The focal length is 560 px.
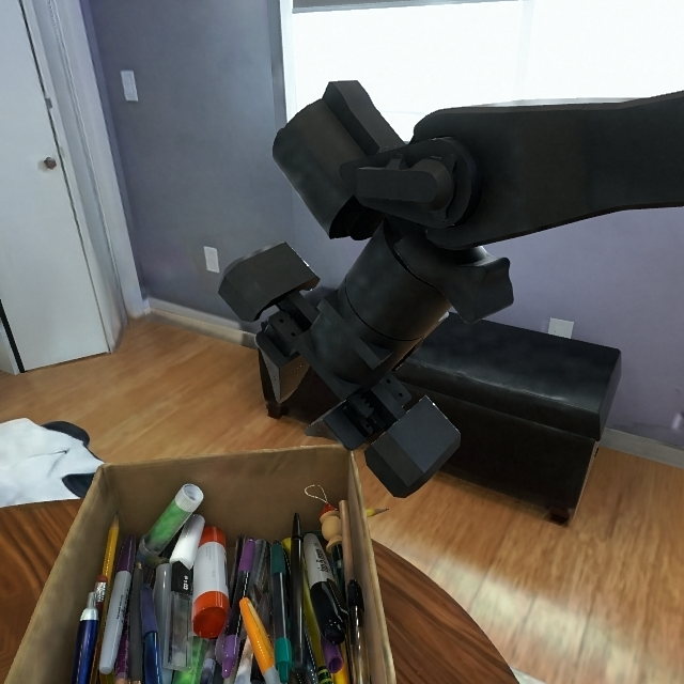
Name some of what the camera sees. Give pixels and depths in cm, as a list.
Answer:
- lead case (180, 648): 36.2 cm
- glue stick (210, 620): 39.4 cm
- green pen (280, 664): 33.9 cm
- dark writing utensil (297, 537): 45.2 cm
- thick grey marker (321, 574): 40.5 cm

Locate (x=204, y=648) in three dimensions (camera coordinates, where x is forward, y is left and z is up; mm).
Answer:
(387, 94, -210)

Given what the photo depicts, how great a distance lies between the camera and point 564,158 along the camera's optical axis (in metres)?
0.20

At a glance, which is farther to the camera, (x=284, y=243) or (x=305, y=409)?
(x=305, y=409)

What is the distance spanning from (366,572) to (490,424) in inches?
56.04

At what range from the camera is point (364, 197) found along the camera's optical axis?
25.8cm

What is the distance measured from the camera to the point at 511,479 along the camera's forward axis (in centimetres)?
178.8

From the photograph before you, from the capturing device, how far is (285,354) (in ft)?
1.23

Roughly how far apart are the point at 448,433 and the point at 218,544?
22.2cm

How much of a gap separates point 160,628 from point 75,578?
68 mm

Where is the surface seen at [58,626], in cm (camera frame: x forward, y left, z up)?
(35.6, 17.9, -18.0)

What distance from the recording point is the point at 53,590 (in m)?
0.35

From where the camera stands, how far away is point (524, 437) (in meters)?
1.68

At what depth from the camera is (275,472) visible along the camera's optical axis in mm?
466

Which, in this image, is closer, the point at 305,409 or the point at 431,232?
the point at 431,232

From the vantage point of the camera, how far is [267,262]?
373 millimetres

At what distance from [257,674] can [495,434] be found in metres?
1.48
